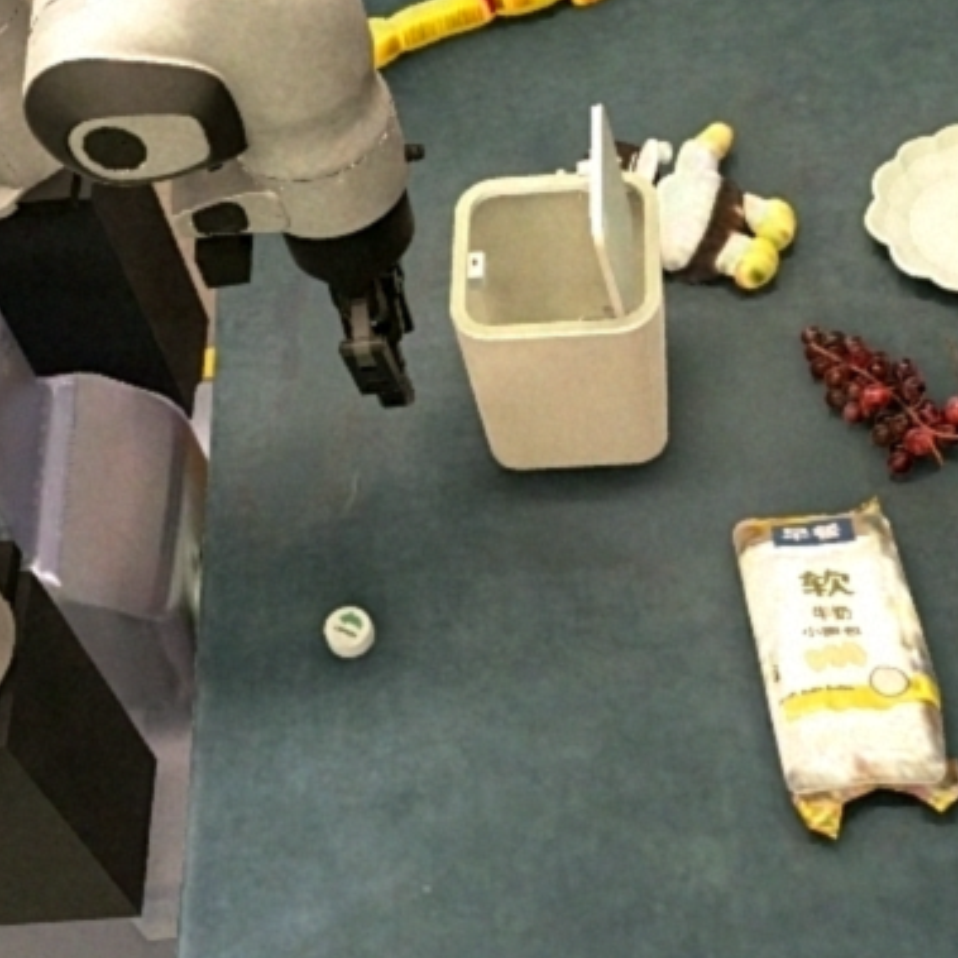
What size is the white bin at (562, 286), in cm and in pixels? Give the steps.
Real span ≈ 20.6 cm
Edges: (550, 174), (565, 467)
Span in pixels = sqrt((565 - 550)^2 + (467 - 174)^2) = 293 px
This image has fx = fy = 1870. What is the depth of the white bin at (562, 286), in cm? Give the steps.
Distance = focal length * real span / span in pixels = 1870 * 20.6 / 293 = 131.5 cm
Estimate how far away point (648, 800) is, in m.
1.187
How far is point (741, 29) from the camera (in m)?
1.567
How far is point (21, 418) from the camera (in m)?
1.514
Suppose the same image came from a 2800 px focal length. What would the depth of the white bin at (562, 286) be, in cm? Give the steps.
Distance = focal length * real span / span in pixels = 2800 * 20.6 / 293 = 196.9 cm
